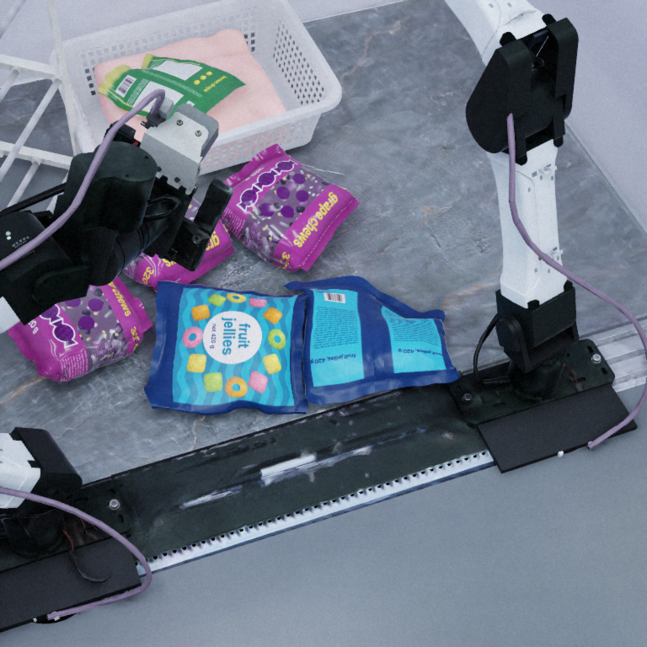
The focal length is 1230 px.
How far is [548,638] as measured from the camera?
51.29 inches

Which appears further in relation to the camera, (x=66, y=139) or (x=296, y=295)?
(x=66, y=139)

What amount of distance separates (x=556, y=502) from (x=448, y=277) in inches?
13.94

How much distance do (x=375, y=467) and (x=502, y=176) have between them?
369 millimetres

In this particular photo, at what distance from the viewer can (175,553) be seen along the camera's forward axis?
1353 millimetres

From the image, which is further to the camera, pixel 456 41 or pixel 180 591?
pixel 456 41

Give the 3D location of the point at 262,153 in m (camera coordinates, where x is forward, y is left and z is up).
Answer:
(1.656, 0.082, 0.229)

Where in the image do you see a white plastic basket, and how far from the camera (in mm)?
[82,100], 1785 mm

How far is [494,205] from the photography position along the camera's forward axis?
1703 millimetres

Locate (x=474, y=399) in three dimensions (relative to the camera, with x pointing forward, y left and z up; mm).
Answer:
(1479, -182, -92)

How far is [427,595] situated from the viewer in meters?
1.330

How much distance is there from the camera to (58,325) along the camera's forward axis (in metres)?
1.452

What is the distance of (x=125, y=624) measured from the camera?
4.261 ft

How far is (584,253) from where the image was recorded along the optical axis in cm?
165.2

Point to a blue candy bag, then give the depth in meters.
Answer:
(237, 342), 1.472 meters

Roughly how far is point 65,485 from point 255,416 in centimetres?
29.0

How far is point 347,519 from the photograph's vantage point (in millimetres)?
1385

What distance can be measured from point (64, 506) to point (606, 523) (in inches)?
23.79

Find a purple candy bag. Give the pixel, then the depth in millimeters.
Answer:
[281, 216], 1591 millimeters

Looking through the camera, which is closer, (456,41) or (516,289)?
(516,289)
